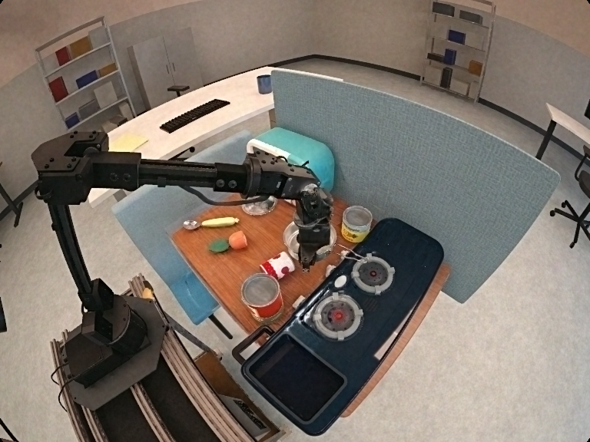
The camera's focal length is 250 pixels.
gripper aperture needed for the red tomato sauce can at (265,299)? Roughly 6.6 centimeters
Find the distance between the red tomato sauce can at (265,299) and the camera. Roughly 40.6 centimeters
distance the dark blue toy stove at (359,341) and the red tomato sauce can at (265,299) Roughly 17.3 centimeters
